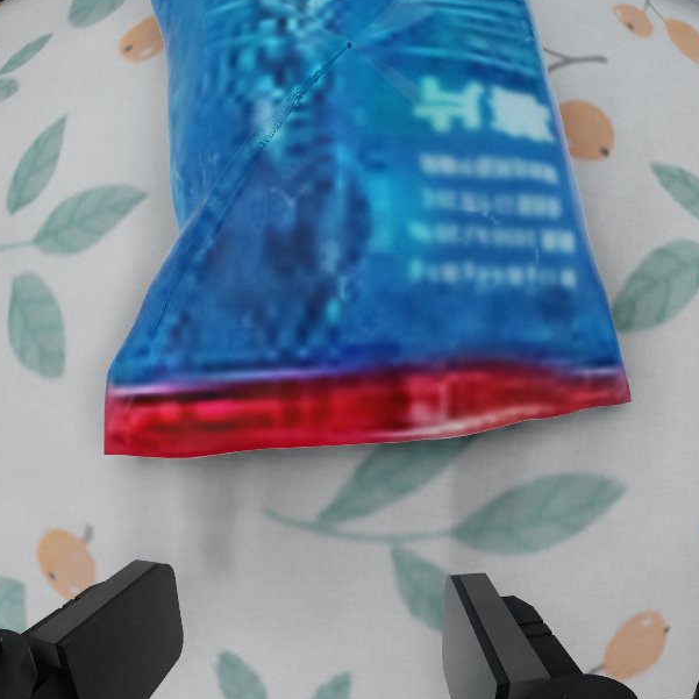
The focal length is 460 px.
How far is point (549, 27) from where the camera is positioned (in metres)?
0.112

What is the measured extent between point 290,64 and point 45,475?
0.121 metres

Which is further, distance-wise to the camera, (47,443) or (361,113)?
(47,443)

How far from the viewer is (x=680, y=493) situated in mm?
98

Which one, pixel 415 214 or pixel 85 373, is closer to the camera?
pixel 415 214

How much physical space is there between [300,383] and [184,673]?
0.303ft

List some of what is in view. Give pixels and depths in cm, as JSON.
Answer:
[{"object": "blue snack bag", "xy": [311, 258], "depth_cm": 8.7}]

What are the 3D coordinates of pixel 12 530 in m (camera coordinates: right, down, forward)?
(-0.105, 0.053, 0.107)

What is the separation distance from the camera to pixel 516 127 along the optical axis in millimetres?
87

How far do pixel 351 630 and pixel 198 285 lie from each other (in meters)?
0.089

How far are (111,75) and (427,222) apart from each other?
0.117 meters

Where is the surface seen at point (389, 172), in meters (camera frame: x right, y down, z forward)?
(0.007, -0.035, 0.086)

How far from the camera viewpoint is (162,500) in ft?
0.346

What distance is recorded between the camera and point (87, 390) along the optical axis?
0.109m

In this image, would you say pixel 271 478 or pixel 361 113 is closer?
pixel 361 113

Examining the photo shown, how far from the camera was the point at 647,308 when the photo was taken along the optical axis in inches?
4.07

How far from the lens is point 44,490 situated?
0.353 ft

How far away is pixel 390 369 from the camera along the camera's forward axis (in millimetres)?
91
